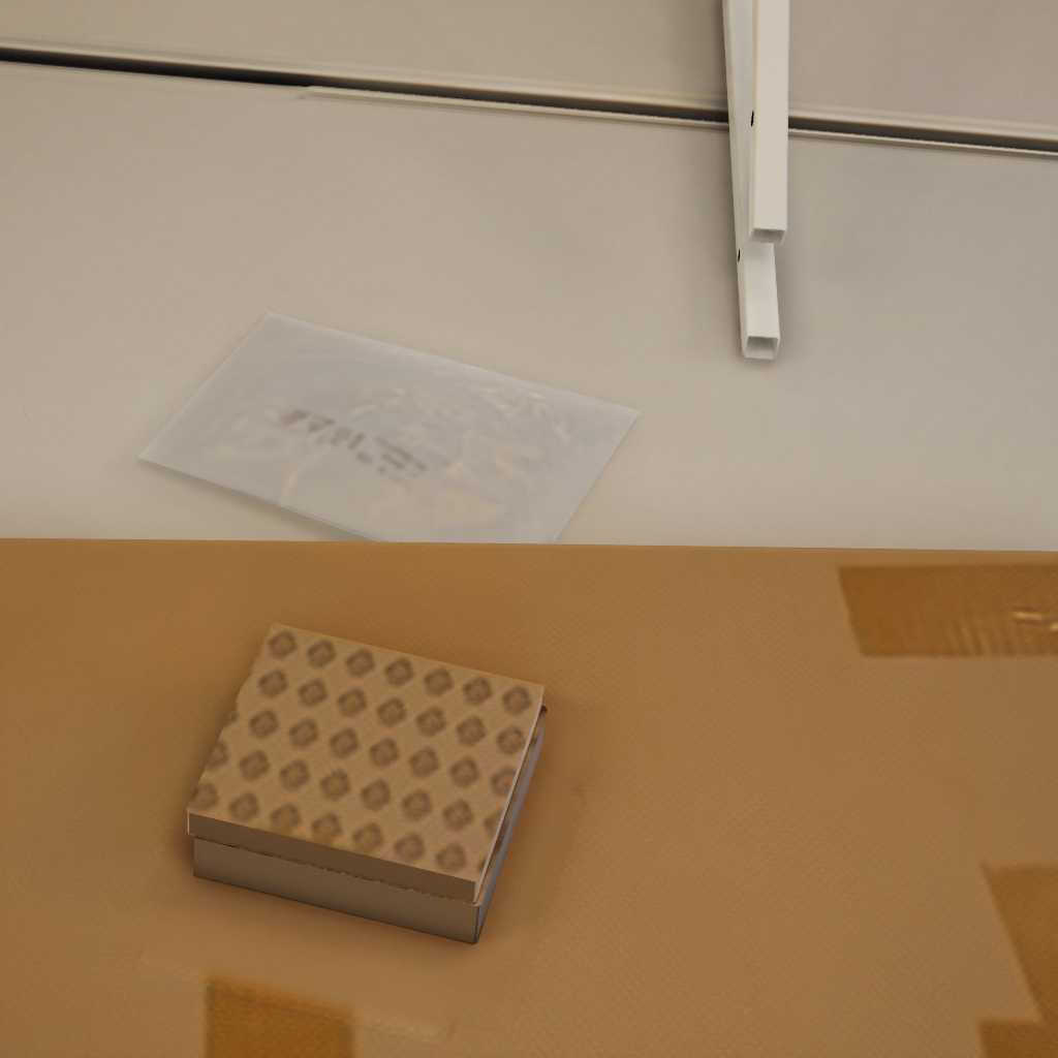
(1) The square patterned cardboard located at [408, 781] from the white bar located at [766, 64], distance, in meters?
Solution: It's about 0.45 meters.
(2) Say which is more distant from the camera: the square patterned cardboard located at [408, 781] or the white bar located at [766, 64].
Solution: Farther: the white bar
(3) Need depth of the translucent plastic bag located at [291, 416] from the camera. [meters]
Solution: Depth: 1.21 meters.
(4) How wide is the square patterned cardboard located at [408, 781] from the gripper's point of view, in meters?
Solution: Probably around 0.11 meters.
